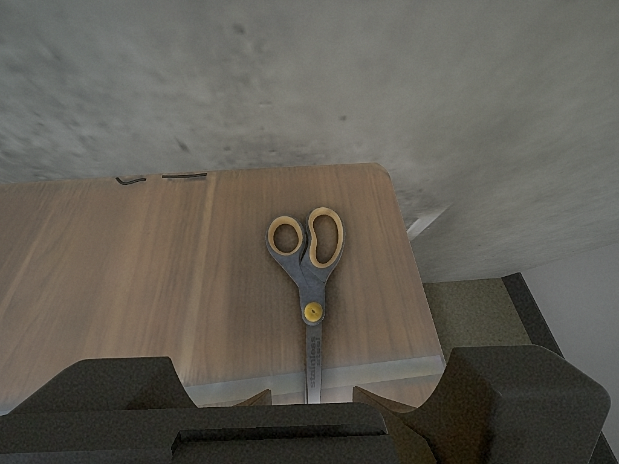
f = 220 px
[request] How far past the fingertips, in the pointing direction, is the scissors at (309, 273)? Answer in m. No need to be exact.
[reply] 0.08 m.
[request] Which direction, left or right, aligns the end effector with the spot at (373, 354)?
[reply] Right.
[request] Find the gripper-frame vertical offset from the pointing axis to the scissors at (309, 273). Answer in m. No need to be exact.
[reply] 0.04 m up.
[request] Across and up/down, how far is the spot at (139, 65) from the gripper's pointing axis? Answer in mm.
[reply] 128 mm to the left, then 210 mm up.
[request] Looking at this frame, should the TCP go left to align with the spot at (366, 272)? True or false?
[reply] False.
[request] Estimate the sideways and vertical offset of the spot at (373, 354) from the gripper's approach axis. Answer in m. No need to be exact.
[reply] 0.05 m to the right, then 0.02 m down.
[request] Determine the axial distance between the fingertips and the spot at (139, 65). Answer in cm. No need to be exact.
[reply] 9 cm.
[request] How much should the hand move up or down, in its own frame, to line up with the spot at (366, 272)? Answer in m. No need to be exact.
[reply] 0.04 m up.
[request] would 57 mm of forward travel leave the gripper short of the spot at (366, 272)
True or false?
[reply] True.
